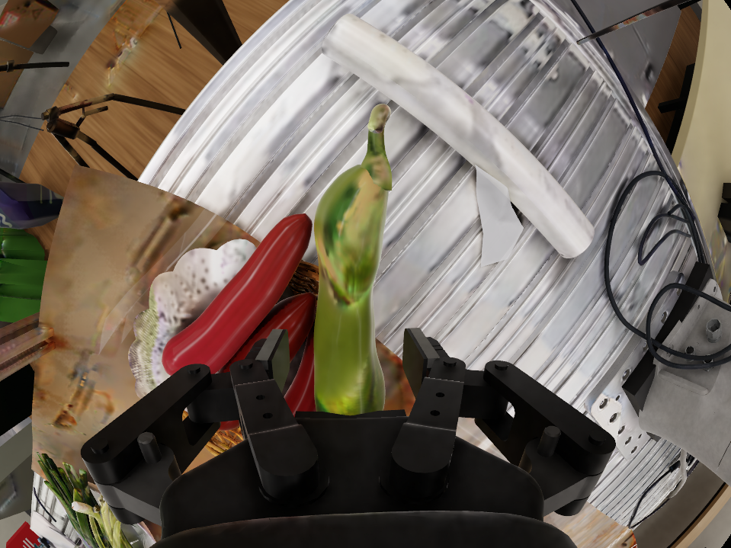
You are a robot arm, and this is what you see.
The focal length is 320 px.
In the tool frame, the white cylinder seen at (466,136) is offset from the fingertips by 87 millimetres to the right, 122 millimetres up and 77 millimetres forward.
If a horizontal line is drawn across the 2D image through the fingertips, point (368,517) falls below it.
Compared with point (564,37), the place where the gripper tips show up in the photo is lower.
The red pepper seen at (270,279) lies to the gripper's left.
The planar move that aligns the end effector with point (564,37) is 229 millimetres to the right and 263 millimetres up.
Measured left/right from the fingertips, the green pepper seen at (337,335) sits 5 millimetres to the left.
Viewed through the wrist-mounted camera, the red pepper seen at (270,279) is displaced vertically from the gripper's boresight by 24 millimetres up.
